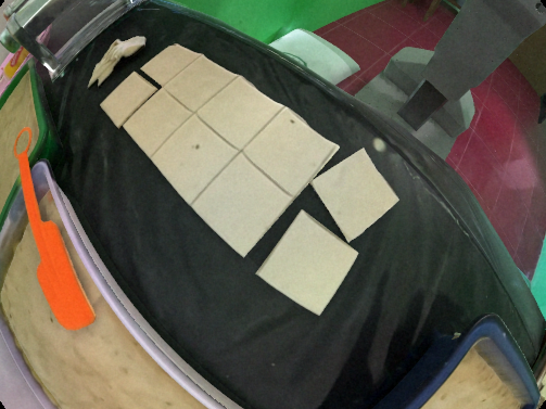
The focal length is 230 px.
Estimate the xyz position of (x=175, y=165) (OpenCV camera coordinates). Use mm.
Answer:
(-74, -30, 163)

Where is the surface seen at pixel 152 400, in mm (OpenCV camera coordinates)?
(-92, 150, 114)

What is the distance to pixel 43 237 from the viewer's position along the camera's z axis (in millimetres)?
121

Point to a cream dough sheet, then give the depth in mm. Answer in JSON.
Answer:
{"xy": [310, 263], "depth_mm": 148}

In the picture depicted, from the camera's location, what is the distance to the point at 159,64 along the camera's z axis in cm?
18.6

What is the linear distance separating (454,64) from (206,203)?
82.0 centimetres

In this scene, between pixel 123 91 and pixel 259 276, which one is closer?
pixel 259 276

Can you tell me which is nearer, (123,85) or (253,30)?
(123,85)

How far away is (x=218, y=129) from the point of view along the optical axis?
0.17 meters

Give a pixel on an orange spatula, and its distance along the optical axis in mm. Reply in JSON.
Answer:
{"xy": [73, 317], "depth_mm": 120}

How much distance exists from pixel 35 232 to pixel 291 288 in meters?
0.21

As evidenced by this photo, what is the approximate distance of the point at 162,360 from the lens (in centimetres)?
9.5

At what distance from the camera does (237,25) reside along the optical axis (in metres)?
0.86

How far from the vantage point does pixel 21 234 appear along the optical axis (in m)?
0.13

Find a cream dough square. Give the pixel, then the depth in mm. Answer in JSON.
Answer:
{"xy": [152, 119], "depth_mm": 172}

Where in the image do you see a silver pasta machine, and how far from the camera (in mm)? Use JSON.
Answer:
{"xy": [63, 64], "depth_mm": 198}

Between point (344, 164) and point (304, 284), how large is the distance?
0.09m

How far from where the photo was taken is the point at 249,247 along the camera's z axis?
0.15 metres

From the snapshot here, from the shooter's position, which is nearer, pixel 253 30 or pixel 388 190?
pixel 388 190

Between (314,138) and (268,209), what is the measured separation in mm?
63

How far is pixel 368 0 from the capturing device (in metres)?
1.29
